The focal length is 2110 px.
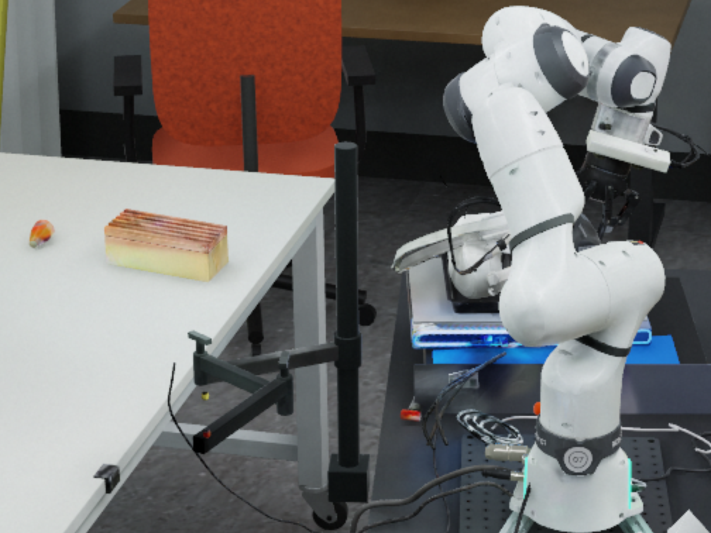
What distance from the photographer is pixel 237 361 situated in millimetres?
3079

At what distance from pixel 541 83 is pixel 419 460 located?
2.165 feet

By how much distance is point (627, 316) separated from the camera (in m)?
2.84

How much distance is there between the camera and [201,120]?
5.16 metres

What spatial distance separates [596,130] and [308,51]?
70.68 inches

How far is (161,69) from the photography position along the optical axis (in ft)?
16.66

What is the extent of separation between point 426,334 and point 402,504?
15.27 inches

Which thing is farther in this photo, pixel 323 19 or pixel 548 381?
pixel 323 19

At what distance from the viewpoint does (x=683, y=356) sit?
3368 millimetres

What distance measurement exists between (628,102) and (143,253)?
1032 millimetres

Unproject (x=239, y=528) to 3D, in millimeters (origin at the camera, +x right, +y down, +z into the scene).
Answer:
(-252, 567, 4585)

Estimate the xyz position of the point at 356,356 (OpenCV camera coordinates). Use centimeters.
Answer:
(0.1, 13.3, 313.0)

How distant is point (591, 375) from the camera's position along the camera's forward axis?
285.5 cm

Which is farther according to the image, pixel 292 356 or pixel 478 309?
pixel 478 309

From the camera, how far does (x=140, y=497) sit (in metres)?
4.72

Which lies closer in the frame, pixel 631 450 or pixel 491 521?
pixel 491 521

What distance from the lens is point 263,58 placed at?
508.9 cm
